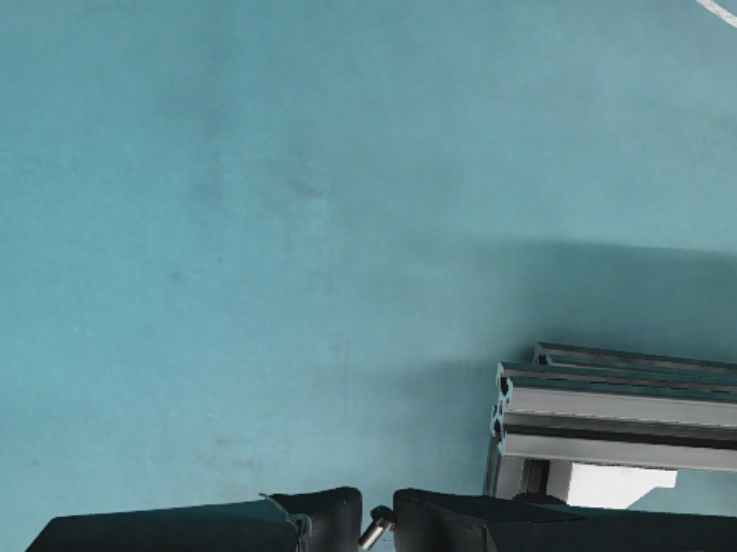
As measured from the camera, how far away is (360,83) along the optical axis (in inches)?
9.88

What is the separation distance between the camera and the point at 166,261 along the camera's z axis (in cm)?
25.9

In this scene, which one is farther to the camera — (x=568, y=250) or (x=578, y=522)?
(x=568, y=250)

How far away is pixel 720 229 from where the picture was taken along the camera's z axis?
0.865 feet

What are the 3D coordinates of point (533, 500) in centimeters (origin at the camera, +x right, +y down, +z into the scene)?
(4.1, 5.6, 22.7)

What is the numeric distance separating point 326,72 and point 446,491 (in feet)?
0.426

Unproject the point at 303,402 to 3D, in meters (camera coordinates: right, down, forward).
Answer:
(-0.019, 0.038, 0.270)

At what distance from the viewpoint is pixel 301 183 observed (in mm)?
256

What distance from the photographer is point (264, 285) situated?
262mm

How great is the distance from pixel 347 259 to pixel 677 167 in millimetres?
97

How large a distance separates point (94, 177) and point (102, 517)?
18.1 centimetres

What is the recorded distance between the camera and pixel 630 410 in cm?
23.2

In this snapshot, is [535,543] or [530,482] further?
[530,482]

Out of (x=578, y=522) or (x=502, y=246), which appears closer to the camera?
(x=578, y=522)

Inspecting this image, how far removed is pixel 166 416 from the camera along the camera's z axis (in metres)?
0.269

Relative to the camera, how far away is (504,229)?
0.261m

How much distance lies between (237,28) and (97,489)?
0.469 feet
